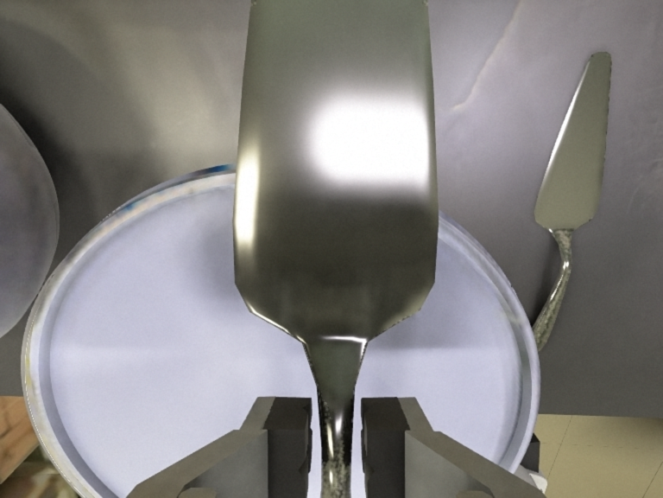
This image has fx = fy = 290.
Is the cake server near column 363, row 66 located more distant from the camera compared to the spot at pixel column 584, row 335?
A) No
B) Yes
A) No
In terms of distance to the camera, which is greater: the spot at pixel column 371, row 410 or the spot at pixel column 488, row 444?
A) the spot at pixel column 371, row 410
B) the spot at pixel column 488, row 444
B) the spot at pixel column 488, row 444
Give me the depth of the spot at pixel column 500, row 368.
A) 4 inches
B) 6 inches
B) 6 inches
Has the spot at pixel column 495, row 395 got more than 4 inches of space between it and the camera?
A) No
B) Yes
B) Yes
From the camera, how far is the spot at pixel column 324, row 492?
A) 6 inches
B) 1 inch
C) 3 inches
C) 3 inches
